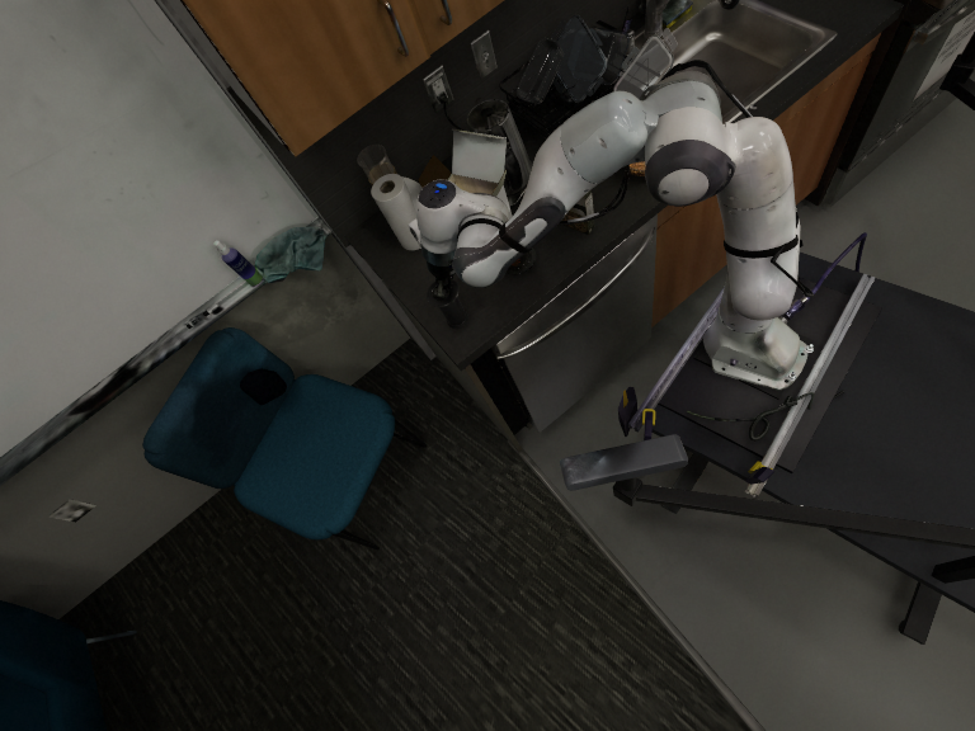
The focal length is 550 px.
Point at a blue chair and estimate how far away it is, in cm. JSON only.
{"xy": [293, 433], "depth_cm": 189.7}
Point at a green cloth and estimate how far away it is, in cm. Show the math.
Pixel: (297, 240)
Opposite edges: (255, 264), (324, 243)
Size in the image = sqrt((324 - 255)^2 + (264 - 243)^2) = 72 px
Physical size: about 21.8 cm
Depth = focal length * physical size / size in the image = 550 * 21.8 / 72 = 166.5 cm
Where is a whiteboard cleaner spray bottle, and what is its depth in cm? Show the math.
Pixel: (248, 269)
Opposite edges: (214, 241), (259, 282)
Size in the image = sqrt((259 - 214)^2 + (282 - 241)^2) = 61 px
Physical size: about 18.7 cm
Depth = focal length * physical size / size in the image = 550 * 18.7 / 61 = 168.6 cm
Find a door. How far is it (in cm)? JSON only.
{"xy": [804, 147], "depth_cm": 184.7}
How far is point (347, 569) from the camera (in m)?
2.10
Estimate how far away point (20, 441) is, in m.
1.63
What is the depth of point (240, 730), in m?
1.95
